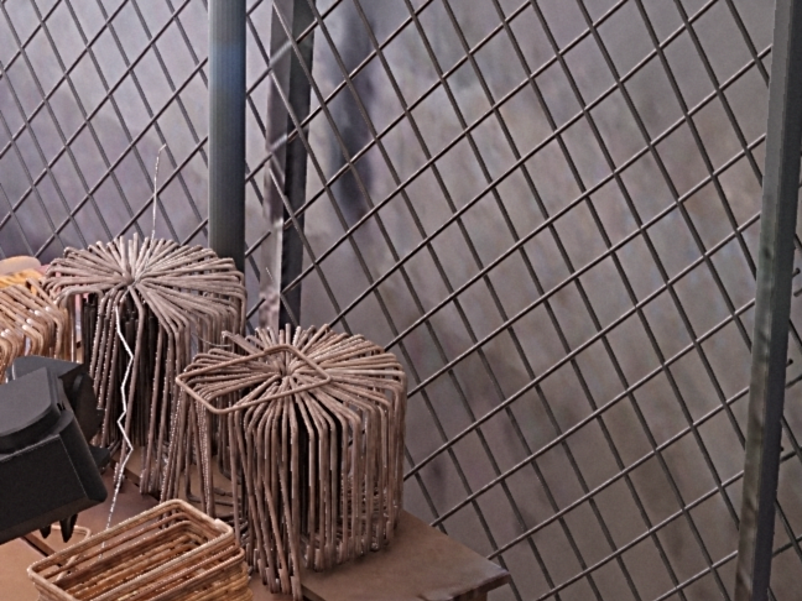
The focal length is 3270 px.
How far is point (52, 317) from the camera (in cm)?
368.1
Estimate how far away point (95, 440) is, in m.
3.708
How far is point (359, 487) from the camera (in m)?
3.527
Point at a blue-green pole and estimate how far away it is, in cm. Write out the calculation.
Position in the image: (222, 26)
Edges: (207, 138), (246, 138)
Span in pixels = 246 − 207 = 39 px
Physical span ≈ 4.5 cm
Depth = focal length × physical span / span in pixels = 3270 × 4.5 / 39 = 377.3 cm
